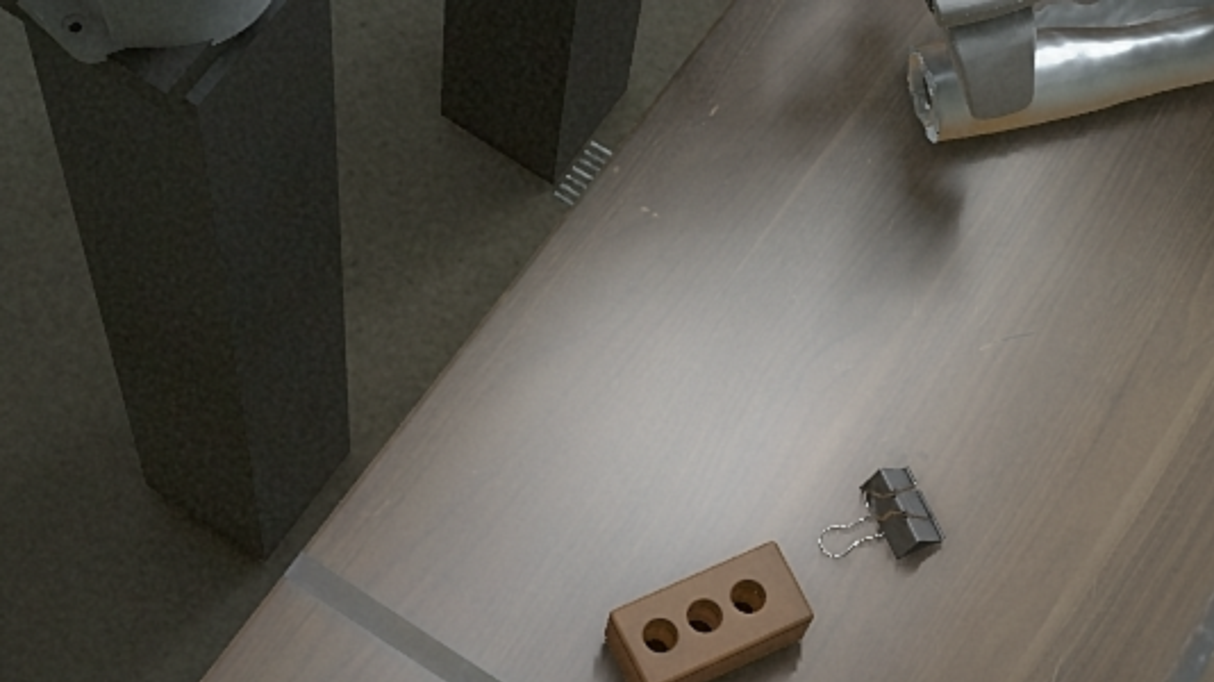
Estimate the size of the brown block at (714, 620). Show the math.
Physical size ≈ 11.5 cm
Opposite edges: (618, 664), (797, 583)
Size in the image = √((797 - 618)² + (664 - 583)²) = 196 px
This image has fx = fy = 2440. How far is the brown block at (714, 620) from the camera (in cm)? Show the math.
Depth = focal length · physical size / size in the image = 2440 · 11.5 / 196 = 143.2 cm
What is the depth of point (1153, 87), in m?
1.579
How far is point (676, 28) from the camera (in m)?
2.595
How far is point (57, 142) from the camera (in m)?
1.714
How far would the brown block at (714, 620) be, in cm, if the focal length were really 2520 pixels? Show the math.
Depth = focal length · physical size / size in the image = 2520 · 11.5 / 196 = 147.9 cm
